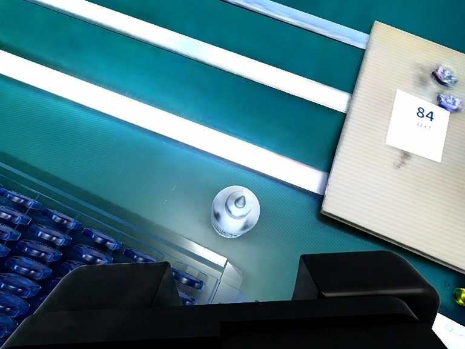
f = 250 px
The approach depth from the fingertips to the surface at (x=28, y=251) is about 130 millimeters.
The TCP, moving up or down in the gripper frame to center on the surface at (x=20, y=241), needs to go 54 millimeters down.
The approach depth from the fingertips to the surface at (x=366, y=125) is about 298 millimeters.
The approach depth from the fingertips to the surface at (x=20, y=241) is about 141 millimeters.
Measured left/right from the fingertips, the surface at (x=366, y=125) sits 223 millimeters right.
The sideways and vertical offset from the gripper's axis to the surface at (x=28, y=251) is 235 millimeters left and 59 millimeters down.
